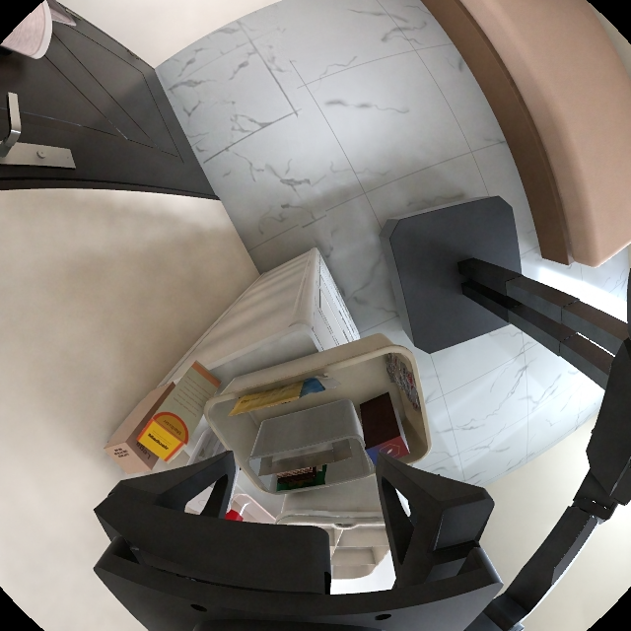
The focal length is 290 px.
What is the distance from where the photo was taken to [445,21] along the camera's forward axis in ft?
2.635

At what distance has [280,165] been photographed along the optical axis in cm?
118.0

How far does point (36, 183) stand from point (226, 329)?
47.8 centimetres

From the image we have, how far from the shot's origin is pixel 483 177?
3.809 feet

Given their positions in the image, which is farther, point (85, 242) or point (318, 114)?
point (318, 114)

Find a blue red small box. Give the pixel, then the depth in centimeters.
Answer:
[375, 428], 32.0 centimeters

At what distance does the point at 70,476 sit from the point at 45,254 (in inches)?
12.44

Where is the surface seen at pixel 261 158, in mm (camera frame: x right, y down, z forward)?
(-247, -724, 1169)

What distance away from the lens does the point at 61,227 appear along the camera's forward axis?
332 mm

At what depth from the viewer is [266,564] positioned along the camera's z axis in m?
0.049

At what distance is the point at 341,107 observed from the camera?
42.55 inches

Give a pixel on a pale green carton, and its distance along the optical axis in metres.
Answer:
(179, 415), 0.273 metres

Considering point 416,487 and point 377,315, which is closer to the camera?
point 416,487

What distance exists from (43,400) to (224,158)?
126.8 centimetres

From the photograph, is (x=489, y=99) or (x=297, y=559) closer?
(x=297, y=559)

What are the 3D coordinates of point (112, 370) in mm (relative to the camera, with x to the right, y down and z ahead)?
(-313, 85, 361)

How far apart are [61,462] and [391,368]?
42.7 cm

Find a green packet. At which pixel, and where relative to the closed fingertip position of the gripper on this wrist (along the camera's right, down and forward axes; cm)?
[319, 480], offset (1.1, 13.3, 18.7)

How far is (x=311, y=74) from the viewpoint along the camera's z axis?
1.020 meters

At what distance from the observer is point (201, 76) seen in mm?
1007

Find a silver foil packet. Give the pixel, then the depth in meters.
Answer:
[407, 386], 0.299 meters
